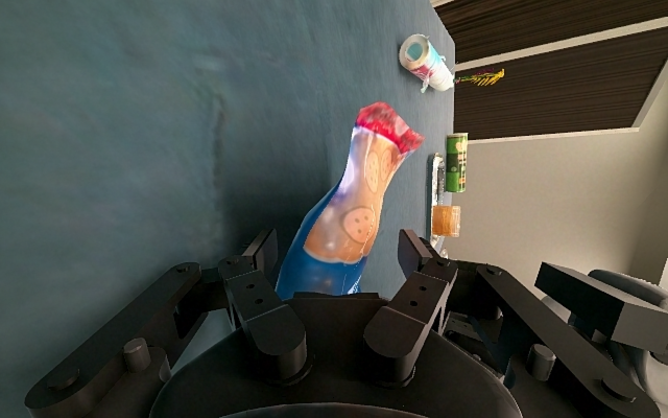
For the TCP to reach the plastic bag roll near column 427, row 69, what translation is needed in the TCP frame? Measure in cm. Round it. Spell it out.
Fourteen centimetres to the right, then sixteen centimetres up, then thirty centimetres forward
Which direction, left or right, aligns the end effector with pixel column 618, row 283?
Right
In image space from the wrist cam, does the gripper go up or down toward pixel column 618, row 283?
Down
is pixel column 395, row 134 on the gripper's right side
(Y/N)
Y
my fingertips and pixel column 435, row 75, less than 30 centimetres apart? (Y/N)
N
